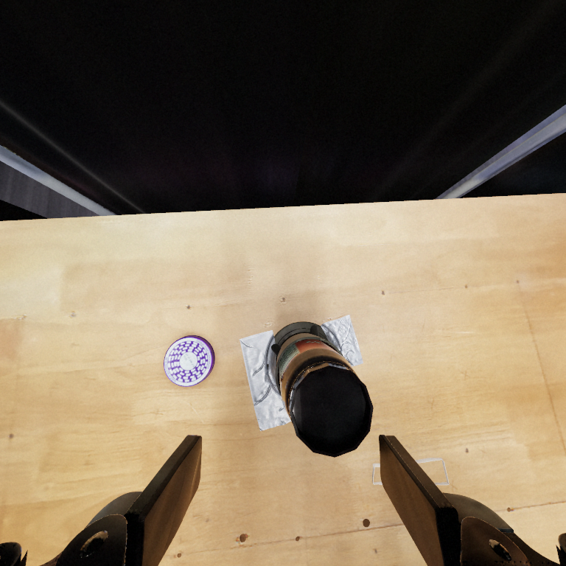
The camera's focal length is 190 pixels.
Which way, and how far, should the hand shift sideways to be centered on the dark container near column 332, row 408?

1.3 in right.

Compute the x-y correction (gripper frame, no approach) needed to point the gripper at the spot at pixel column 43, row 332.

13.2 in left / 1.6 in up.

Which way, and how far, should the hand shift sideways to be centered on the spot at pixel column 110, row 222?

10.5 in left.

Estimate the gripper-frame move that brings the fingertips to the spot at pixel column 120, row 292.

9.4 in left / 3.7 in up / 6.1 in forward.

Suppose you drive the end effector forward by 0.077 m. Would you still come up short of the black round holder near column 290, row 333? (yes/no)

yes

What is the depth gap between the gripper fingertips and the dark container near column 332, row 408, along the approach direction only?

1.5 in forward.

